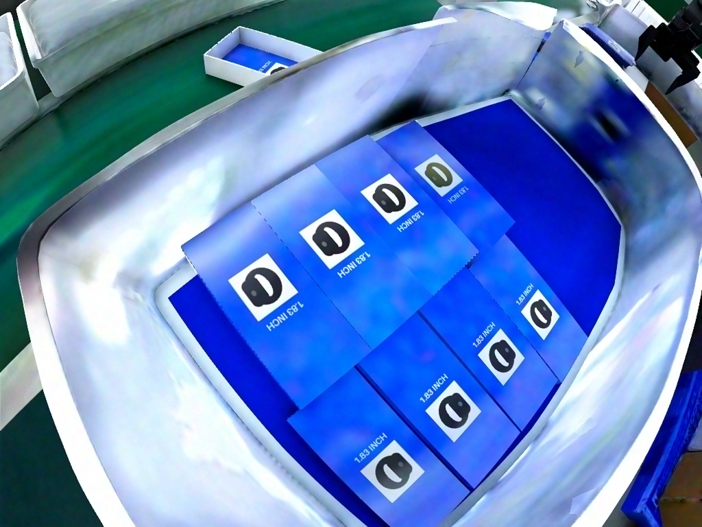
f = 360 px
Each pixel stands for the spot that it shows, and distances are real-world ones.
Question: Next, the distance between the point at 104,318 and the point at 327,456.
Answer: 0.163 meters

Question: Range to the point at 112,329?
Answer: 0.156 meters

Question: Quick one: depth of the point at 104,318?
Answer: 0.154 meters

